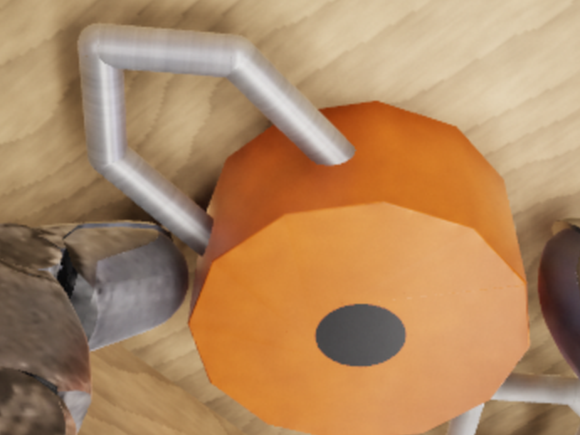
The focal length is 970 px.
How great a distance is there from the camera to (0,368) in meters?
0.10

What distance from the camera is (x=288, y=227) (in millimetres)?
115

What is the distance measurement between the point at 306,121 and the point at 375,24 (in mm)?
17

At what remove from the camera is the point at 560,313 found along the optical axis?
124 millimetres

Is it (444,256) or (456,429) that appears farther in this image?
(456,429)

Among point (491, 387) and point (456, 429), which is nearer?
point (491, 387)

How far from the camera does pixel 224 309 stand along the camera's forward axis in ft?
0.41

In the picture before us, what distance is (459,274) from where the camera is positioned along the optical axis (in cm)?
11.9

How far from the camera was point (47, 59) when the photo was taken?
12.7 centimetres

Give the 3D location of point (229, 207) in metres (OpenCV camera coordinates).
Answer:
(-0.008, -0.001, 0.125)

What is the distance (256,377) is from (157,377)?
0.122 feet

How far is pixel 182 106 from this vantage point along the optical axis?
0.13 metres

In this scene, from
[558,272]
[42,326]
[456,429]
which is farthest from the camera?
[456,429]

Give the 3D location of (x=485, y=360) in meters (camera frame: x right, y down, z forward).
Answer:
(0.026, 0.019, 0.129)

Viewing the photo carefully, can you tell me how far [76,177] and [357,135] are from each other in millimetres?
42

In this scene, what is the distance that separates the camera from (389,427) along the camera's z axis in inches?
5.46

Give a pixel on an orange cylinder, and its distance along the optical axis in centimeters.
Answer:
(308, 313), 12.4 centimeters

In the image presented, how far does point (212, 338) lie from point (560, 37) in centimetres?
6.0
